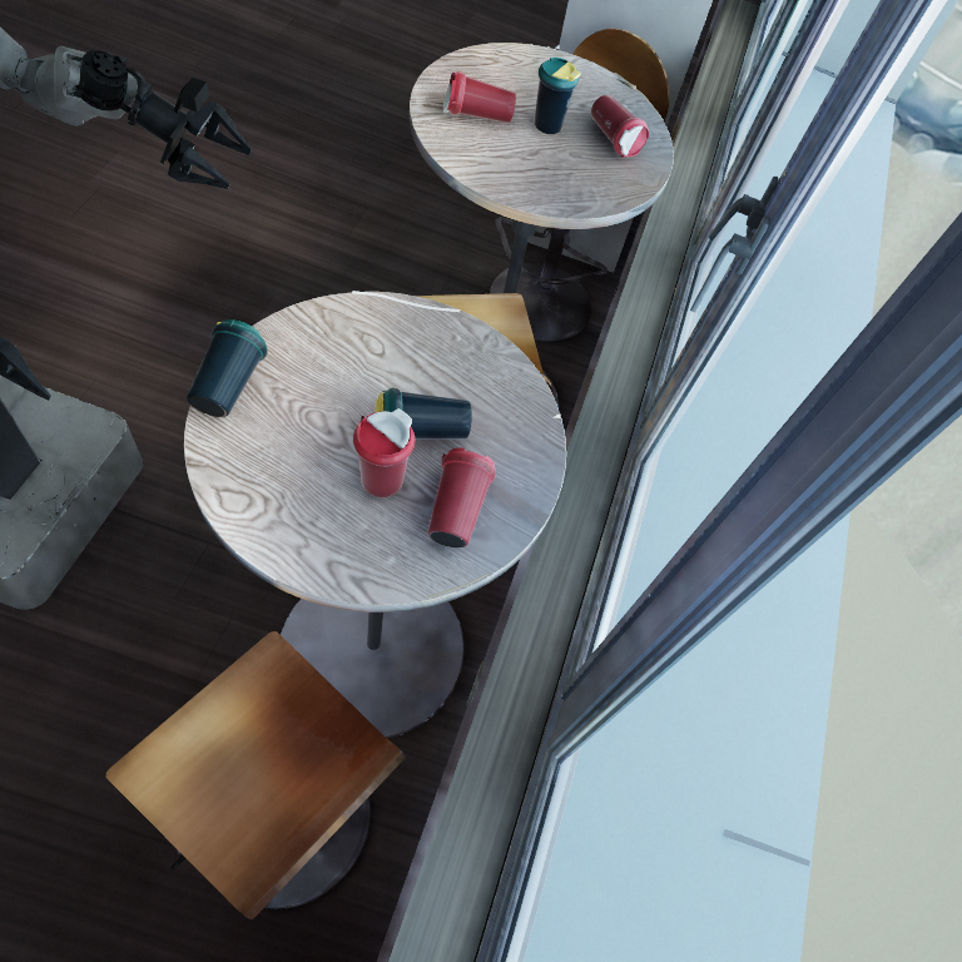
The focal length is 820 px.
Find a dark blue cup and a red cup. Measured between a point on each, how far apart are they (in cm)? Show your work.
Dark blue cup: at (233, 357), depth ≈ 124.6 cm
Red cup: at (456, 480), depth ≈ 122.9 cm
Gap in the image plane ≈ 39.1 cm
Depth gap = 124.6 - 122.9 = 1.7 cm
Total distance = √(gap in the image plane² + depth gap²) = √(39.1² + 1.7²) = 39.1 cm
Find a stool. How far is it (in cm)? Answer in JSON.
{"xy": [307, 773], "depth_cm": 143.6}
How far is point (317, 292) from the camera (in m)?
2.773
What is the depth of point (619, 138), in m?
1.776
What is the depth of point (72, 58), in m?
1.269
